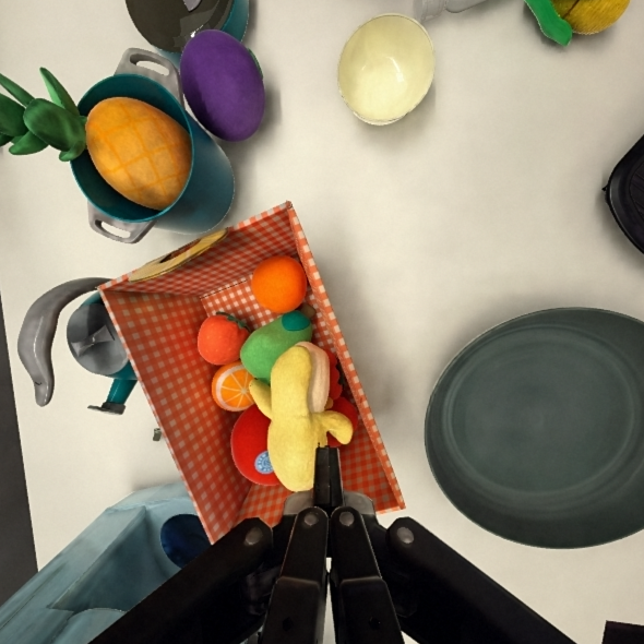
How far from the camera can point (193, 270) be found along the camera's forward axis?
229 millimetres

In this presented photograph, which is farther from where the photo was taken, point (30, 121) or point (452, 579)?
point (30, 121)

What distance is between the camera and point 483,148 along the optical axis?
24.6 centimetres

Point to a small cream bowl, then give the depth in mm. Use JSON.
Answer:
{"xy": [376, 72], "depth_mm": 240}

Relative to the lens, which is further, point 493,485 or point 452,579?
point 493,485

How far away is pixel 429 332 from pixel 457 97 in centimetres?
23.3

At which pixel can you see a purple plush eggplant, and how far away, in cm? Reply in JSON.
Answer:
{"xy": [231, 75], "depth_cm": 20.8}

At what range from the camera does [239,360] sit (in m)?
0.28

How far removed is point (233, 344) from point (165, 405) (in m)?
0.08

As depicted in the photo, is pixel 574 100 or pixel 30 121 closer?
pixel 30 121

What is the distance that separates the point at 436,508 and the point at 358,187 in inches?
15.23

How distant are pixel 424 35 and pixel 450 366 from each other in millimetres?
289

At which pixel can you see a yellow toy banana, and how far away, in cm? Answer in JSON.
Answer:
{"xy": [310, 366], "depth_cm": 20.0}

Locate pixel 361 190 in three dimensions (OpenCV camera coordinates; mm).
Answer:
(42, -140, 266)

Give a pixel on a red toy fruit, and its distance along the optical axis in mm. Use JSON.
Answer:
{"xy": [221, 333], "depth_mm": 250}

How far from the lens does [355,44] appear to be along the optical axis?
22.0 cm

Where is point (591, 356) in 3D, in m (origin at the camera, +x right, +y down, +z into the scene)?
(0.276, 0.034, 0.263)

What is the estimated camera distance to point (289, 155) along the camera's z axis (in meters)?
0.27

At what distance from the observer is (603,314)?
232 millimetres

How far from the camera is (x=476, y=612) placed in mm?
65

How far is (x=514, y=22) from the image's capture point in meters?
0.23

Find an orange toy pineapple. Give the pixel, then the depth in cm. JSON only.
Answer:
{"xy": [152, 146], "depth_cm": 20.3}

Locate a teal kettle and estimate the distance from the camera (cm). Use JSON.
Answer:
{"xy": [35, 343], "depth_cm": 19.5}
